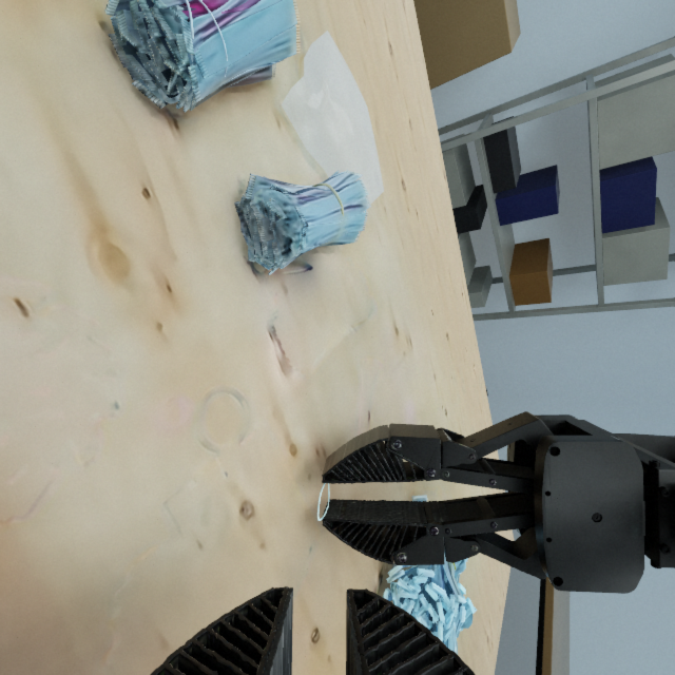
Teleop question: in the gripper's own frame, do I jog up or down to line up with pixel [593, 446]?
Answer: up
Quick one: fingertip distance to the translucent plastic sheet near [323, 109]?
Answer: 27.2 cm
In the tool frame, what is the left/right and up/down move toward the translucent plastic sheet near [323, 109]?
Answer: left by 0.4 cm; up by 24.6 cm
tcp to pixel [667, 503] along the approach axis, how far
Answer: 7.8 cm
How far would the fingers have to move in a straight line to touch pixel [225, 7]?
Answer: 23.7 cm
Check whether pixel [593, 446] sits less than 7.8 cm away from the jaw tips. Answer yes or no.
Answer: no
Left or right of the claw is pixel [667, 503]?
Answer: right
